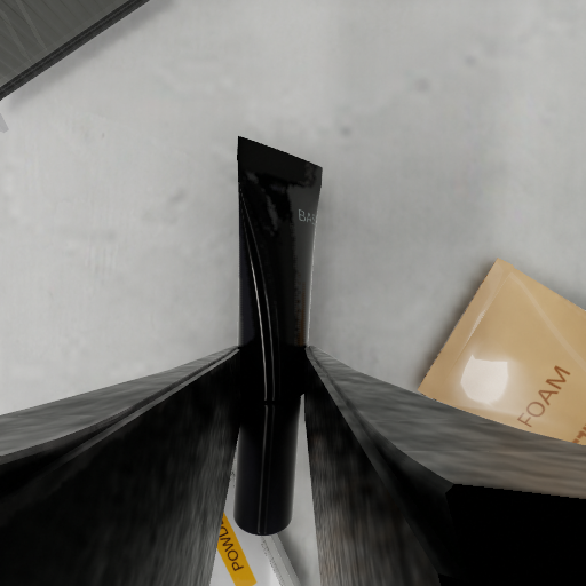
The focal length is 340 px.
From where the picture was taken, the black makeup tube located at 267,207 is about 0.082 m away.
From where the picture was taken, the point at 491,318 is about 0.112 m away.
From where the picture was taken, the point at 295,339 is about 0.083 m away.
